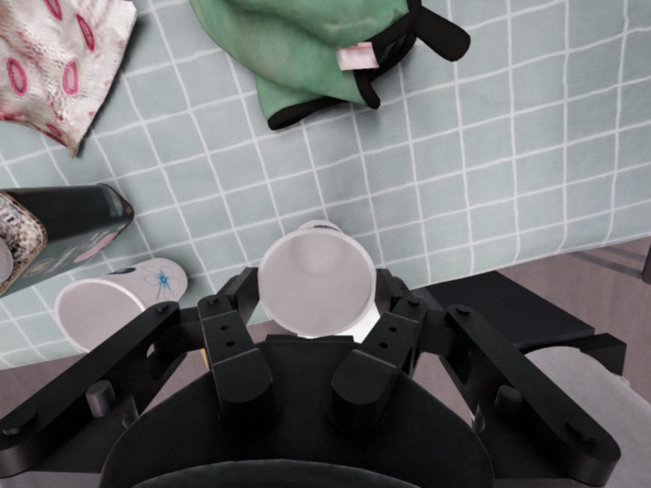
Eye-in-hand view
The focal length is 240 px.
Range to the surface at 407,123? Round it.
23 cm
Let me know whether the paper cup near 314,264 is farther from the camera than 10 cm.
Yes
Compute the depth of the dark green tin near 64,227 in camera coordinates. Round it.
18 cm
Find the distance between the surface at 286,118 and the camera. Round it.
21 cm
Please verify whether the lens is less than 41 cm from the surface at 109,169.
Yes
